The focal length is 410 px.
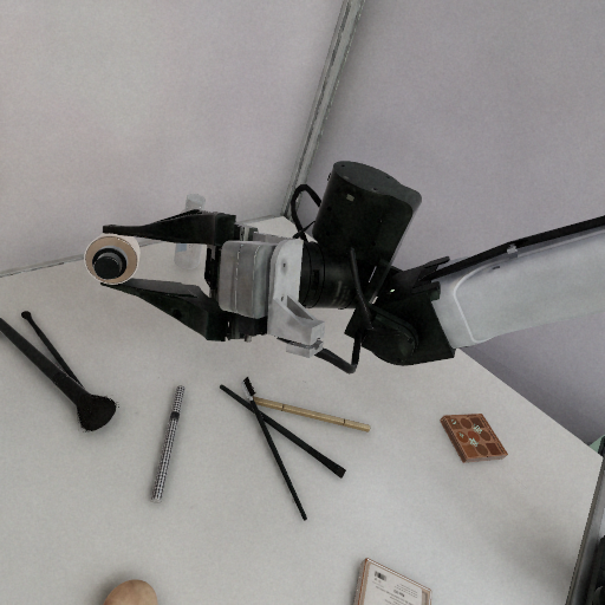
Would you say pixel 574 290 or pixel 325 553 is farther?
pixel 325 553

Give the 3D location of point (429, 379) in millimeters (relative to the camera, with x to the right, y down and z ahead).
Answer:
(195, 119, 622)

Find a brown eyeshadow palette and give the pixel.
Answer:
(468,442)

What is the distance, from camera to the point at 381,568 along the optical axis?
1.237 feet

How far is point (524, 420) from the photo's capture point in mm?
616

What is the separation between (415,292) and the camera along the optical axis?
0.30 meters

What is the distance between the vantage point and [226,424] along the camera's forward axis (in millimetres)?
459

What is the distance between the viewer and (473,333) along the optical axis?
0.974ft

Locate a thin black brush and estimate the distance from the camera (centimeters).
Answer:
(64, 364), 44.9 centimeters

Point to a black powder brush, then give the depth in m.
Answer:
(92,417), 0.399 m

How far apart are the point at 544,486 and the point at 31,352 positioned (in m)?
0.64

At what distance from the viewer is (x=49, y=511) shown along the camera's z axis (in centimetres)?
34.6

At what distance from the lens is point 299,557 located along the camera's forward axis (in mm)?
377

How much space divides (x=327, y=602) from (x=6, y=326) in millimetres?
438

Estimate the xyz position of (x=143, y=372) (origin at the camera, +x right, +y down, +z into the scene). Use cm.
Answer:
(-18.8, 8.3, 47.9)

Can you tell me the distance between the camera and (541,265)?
0.26m

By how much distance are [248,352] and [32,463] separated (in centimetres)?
26.4

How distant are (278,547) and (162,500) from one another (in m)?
0.12

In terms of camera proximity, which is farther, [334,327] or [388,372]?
[334,327]

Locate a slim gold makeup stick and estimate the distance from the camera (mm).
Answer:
[358, 427], 504 mm

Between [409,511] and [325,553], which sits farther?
[409,511]

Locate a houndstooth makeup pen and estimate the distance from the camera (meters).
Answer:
(168,440), 0.414 meters
